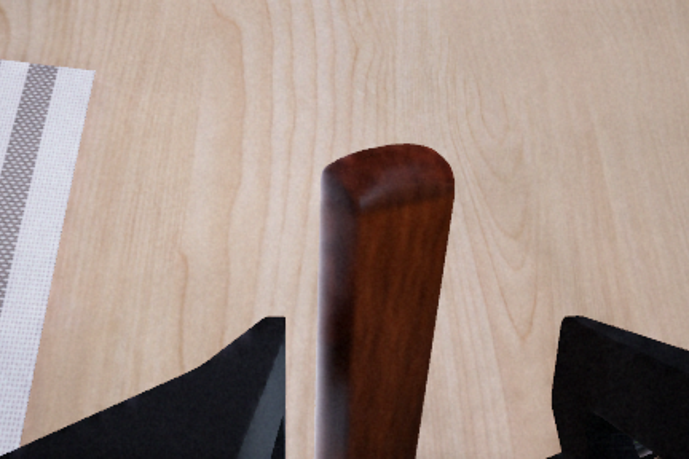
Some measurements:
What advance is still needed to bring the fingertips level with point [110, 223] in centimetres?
20.3 centimetres.
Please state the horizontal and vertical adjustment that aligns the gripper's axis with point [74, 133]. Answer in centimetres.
Left: 10.3 centimetres, down: 4.7 centimetres.
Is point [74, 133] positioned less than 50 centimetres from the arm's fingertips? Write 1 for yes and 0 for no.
1
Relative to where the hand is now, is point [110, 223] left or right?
Left.
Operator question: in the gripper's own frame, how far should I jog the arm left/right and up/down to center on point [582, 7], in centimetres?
Right: 12.6 centimetres, down: 2.4 centimetres.
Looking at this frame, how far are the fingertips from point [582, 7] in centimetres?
38.3 centimetres.
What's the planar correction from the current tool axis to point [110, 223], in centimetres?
Left: 8.6 centimetres, down: 7.2 centimetres.
